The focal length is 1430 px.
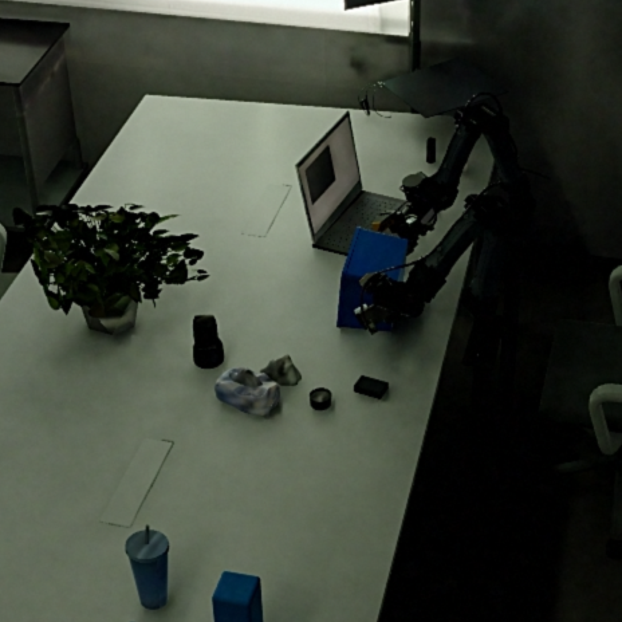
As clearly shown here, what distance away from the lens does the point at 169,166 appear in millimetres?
4544

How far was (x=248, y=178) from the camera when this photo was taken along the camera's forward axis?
4.470 m

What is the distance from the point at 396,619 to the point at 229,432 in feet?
2.801

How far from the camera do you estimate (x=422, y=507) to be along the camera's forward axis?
4.319m

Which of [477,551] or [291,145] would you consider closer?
[477,551]

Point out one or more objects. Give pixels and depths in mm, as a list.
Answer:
- small black desk fan (203, 337): 3626 mm
- blue tall cup (149, 589): 2977 mm
- power bank (370, 386): 3578 mm
- green plant (114, 294): 3730 mm

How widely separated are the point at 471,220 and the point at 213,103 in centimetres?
165.5

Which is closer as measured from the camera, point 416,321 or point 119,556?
point 119,556

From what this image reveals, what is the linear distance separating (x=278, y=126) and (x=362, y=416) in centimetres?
152.2

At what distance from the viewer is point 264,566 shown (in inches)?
122.60

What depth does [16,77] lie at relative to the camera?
194.90 inches

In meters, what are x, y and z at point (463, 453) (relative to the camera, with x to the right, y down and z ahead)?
(0.481, 0.451, 4.512)

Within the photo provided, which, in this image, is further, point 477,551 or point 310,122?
point 310,122

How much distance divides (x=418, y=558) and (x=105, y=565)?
4.205 ft

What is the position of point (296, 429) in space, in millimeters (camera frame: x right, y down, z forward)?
(-34, 289, 3483)

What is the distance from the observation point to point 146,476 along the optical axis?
3358mm

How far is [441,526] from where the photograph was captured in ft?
13.949

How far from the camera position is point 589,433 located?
443.5 centimetres
